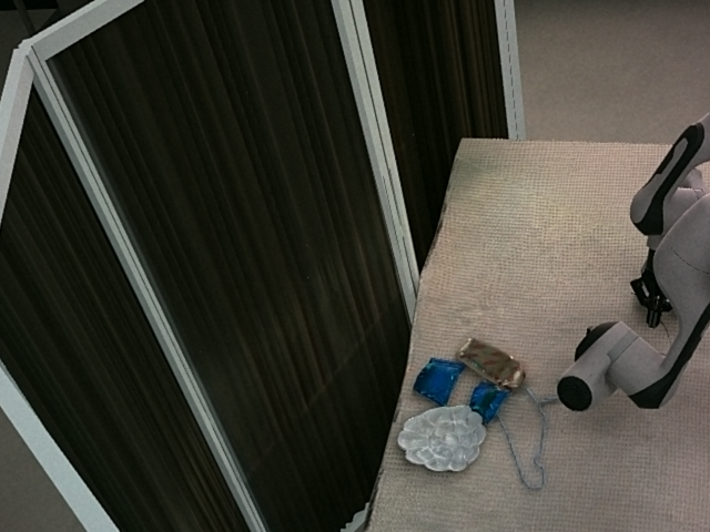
(1) What's the camera's distance to the blue packet at pixel (438,371)?
Solution: 2.20m or so.
(2) Check whether the spot at pixel (340,99) lies at a greater depth than the spot at pixel (560,194). Write 1 for yes and 0 for no.
Solution: 0
(3) Say the depth of the white flower shaped tray at pixel (455,427).
Solution: I'd say 2.10m.
(4) Compared to the spot at pixel (37,78), how much farther from the lens is the gold snack packet at pixel (505,374)?
Solution: by 0.65m
(5) how far the gold snack packet at pixel (505,374) from the white flower shaped tray at pixel (455,427)
Solution: Estimated: 0.16m.
(6) Let me know the depth of the spot at pixel (612,408).
Solution: About 2.06m from the camera.
